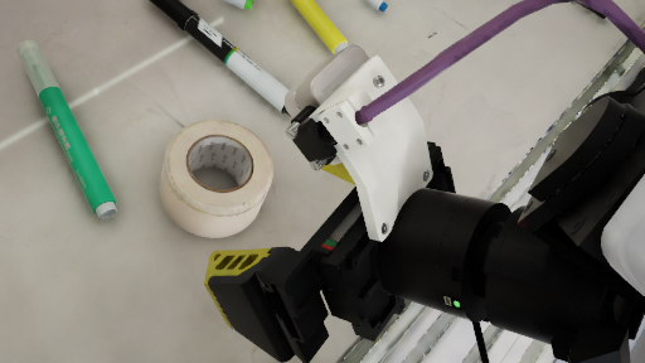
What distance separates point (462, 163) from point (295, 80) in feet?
0.49

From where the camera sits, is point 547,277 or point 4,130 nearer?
point 547,277

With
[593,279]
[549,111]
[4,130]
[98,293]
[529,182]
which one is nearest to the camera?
[593,279]

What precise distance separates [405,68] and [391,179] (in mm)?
275

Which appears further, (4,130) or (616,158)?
(4,130)

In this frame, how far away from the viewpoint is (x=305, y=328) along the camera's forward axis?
309mm

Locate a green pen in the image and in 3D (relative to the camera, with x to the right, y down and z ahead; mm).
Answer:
(81,167), at (-152, -9, 410)

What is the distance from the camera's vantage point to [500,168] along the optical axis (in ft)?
1.74

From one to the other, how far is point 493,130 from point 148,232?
0.30m

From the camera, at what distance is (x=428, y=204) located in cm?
30.6

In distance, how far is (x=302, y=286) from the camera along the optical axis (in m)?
0.30

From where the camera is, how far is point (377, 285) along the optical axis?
1.037 feet

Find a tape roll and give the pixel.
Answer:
[242, 160]

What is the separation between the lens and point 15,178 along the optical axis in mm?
410

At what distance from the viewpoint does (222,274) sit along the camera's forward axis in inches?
12.78

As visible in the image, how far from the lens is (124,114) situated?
0.45m

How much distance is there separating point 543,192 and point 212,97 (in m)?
0.31

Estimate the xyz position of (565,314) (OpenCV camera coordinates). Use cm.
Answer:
(9.6, 5.2, 25.7)

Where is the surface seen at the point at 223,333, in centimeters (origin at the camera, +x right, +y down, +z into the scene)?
(-6.1, 9.3, 39.9)

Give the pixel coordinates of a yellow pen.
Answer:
(321, 24)
